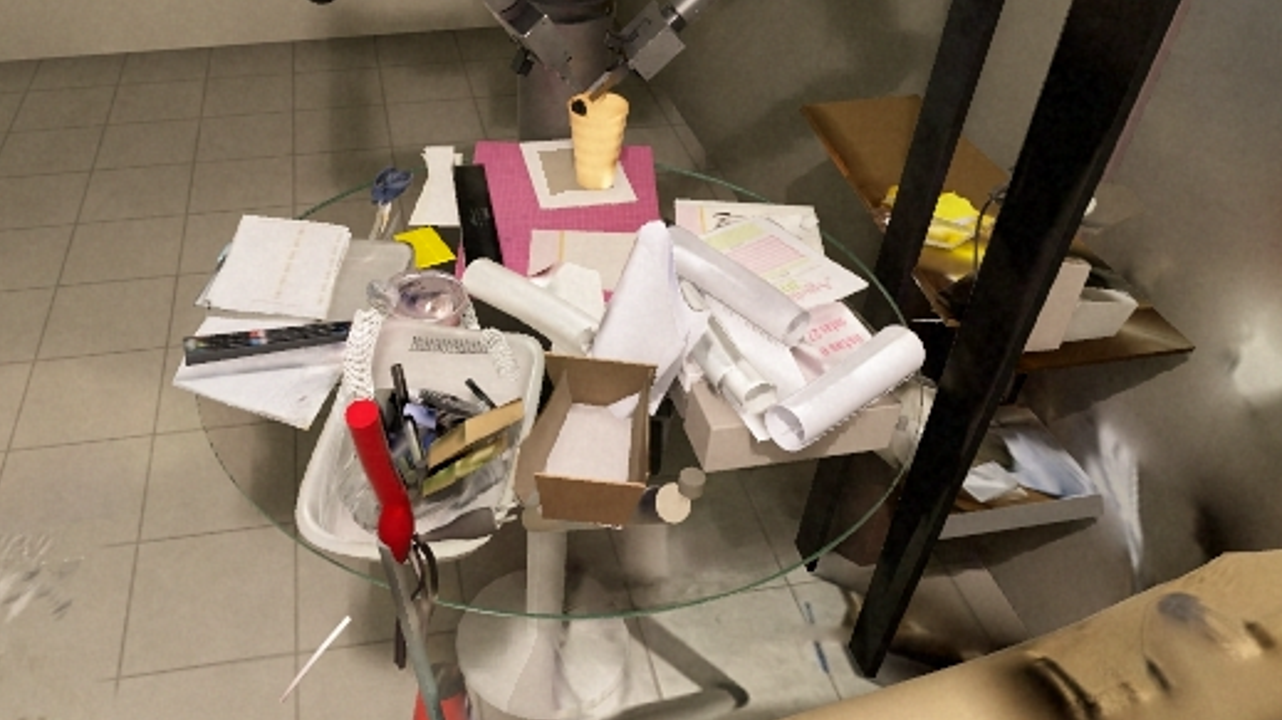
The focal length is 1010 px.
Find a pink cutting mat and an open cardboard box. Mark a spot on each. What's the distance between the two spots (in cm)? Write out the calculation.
Pink cutting mat: at (516, 179), depth ≈ 164.1 cm
Open cardboard box: at (587, 449), depth ≈ 117.0 cm
Gap across the image ≈ 41.1 cm
Depth gap = 164.1 - 117.0 = 47.1 cm
Straight-line distance = √(gap across the image² + depth gap²) = √(41.1² + 47.1²) = 62.5 cm
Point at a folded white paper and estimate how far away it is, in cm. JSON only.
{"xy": [644, 285], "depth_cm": 117.5}
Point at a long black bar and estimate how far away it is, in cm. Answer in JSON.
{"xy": [473, 236], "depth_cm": 150.8}
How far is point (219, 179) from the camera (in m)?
3.101
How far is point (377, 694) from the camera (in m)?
1.753
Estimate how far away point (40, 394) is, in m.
2.348
